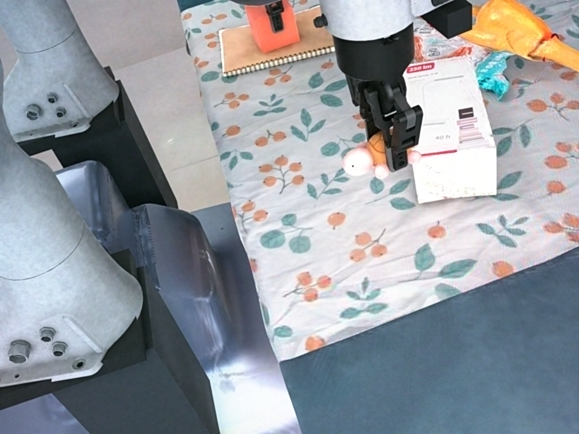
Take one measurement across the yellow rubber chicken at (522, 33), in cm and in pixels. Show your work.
Real span ≈ 6.7 cm
Opposite edges: (517, 54), (529, 9)
Span in pixels = √((529 - 517)² + (54 - 9)²) = 47 px
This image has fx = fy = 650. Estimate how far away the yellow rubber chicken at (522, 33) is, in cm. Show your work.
Distance = focal length · real span / span in pixels = 650 · 6.7 / 47 = 92.7 cm
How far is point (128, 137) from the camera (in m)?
1.177
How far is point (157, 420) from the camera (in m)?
0.907
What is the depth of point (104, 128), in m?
1.135
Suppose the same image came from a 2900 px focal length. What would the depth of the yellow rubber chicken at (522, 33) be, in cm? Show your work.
Distance = focal length · real span / span in pixels = 2900 · 6.7 / 47 = 413.4 cm
